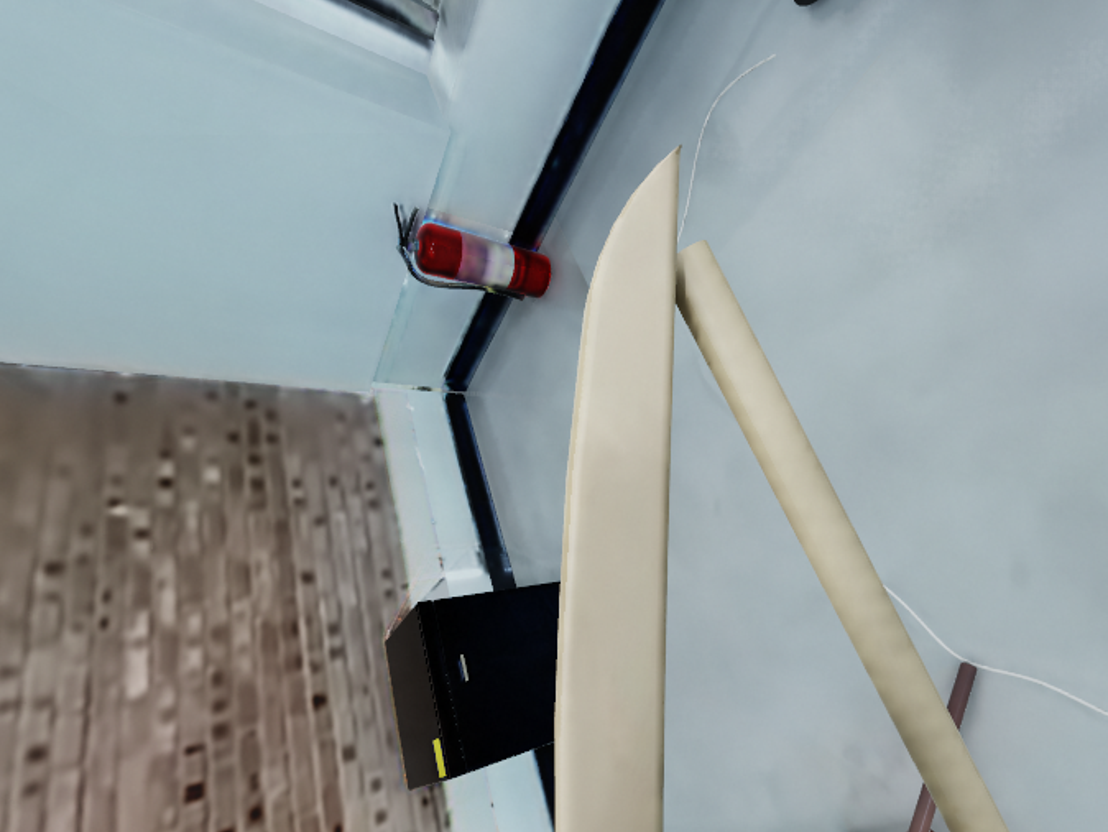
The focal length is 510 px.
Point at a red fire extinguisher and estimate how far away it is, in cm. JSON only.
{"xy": [470, 257], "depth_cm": 147.7}
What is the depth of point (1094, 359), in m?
0.636
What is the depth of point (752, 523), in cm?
104.7
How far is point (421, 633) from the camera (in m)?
1.269
